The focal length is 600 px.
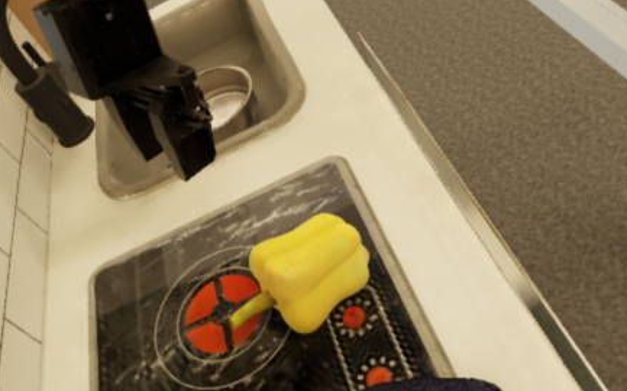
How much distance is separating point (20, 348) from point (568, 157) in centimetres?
105.4

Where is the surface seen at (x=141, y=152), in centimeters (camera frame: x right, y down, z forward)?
(-10.2, -2.5, 34.8)

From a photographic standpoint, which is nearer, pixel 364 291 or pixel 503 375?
pixel 503 375

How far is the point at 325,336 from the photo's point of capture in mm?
316

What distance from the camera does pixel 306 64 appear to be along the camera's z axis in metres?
0.48

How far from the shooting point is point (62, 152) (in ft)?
1.70

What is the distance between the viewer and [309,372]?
0.31m

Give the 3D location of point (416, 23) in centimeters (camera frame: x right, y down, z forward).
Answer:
(26.6, -44.9, 157.7)

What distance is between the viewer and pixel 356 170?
38.8 centimetres

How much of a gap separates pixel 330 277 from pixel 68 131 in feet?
1.04

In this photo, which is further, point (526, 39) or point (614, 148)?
point (526, 39)

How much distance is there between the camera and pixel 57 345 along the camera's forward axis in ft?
1.25

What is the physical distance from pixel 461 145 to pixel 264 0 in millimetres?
798

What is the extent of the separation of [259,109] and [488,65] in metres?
0.96

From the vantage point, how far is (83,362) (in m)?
0.36

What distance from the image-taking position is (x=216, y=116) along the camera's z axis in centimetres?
58.5

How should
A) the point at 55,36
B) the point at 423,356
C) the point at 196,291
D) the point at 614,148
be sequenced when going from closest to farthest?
the point at 55,36, the point at 423,356, the point at 196,291, the point at 614,148
